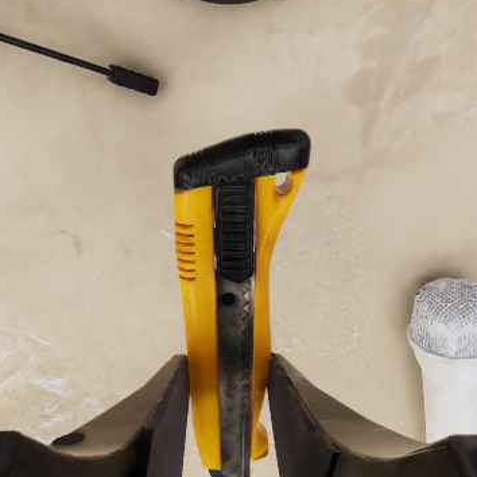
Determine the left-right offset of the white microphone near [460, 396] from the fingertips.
0.141 meters right
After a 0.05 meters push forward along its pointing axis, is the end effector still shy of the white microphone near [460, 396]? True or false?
false
